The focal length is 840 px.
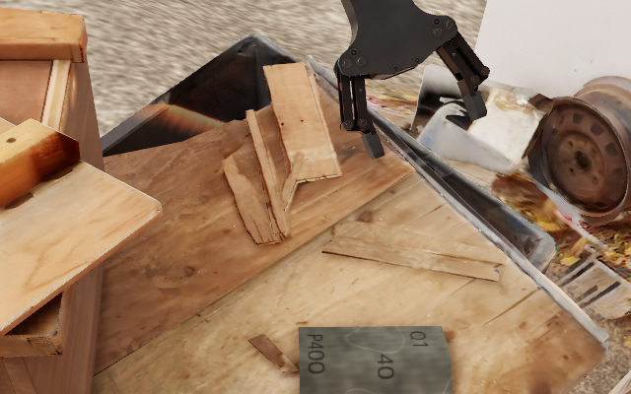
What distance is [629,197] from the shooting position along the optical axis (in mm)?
2185

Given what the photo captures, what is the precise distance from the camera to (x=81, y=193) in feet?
1.455

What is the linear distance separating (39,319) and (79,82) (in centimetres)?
22.0

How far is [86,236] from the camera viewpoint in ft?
1.371

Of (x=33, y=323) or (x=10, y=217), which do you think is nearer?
(x=33, y=323)

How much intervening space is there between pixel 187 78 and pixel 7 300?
48.3 cm

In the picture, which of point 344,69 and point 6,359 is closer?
point 6,359

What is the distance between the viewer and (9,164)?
424 millimetres

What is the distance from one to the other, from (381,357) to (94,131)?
0.888 ft

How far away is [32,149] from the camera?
433 millimetres

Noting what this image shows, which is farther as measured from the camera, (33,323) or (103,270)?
(103,270)

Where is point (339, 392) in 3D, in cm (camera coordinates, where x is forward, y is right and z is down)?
(61.5, 1.8, 14.3)

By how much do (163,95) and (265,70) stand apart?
0.102 meters

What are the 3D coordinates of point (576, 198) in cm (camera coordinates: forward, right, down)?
(227.4, 70.3, 0.4)

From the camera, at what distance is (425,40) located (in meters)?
0.597

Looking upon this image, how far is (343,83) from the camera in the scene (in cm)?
59.3

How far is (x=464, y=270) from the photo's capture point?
68.7 centimetres
